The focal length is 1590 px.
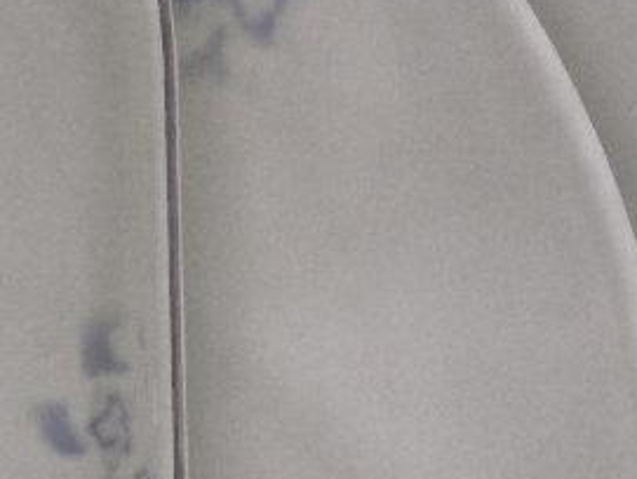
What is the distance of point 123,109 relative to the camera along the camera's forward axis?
17.0cm

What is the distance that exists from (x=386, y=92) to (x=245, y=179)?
0.065 feet

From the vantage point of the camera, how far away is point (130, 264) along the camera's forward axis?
16.7 centimetres

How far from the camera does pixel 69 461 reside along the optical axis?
0.172m

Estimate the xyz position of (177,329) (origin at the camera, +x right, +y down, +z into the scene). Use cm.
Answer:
(-1.4, 0.9, 15.3)

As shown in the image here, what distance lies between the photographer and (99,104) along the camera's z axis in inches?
6.76

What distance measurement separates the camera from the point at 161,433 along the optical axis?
15.3 centimetres

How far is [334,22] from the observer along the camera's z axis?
0.163 metres

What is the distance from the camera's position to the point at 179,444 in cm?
15.2

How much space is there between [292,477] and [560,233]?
41 mm

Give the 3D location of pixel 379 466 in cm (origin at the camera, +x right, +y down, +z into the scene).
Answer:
(0.6, 2.3, 16.4)

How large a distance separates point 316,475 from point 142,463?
19mm

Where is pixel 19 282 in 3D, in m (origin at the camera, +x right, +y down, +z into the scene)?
(-0.033, 0.005, 0.176)

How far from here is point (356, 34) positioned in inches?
6.35

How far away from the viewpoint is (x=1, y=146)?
177 mm

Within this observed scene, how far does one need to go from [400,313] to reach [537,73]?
0.030 meters
